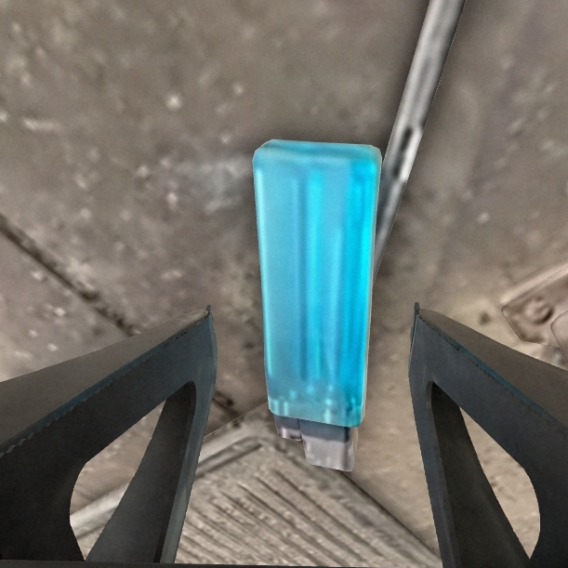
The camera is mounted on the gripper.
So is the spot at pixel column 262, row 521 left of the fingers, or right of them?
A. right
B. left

B.

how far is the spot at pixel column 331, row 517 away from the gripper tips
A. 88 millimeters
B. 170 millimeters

A.

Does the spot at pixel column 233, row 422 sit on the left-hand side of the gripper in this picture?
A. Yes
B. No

A.

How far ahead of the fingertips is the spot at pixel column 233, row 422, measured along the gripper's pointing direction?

11 millimeters

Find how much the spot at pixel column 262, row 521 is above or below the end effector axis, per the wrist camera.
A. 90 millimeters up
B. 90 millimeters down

B.

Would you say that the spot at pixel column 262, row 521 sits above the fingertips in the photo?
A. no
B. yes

A.

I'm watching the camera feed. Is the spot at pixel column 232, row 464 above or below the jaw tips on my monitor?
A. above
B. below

B.

